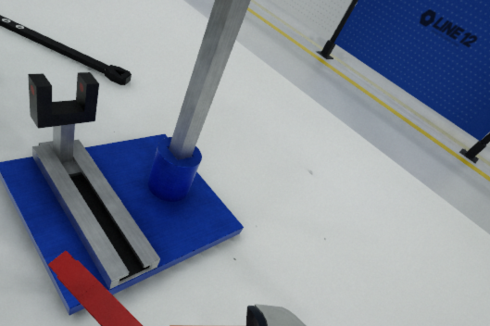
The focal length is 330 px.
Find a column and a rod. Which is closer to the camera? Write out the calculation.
Column: at (186, 132), depth ≈ 24.1 cm
Rod: at (113, 74), depth ≈ 38.5 cm
Depths: 24.1 < 38.5
Closer: column
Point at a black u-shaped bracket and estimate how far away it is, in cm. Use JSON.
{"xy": [42, 99], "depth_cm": 21.1}
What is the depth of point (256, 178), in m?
0.365
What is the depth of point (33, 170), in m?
0.253
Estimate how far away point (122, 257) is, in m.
0.228
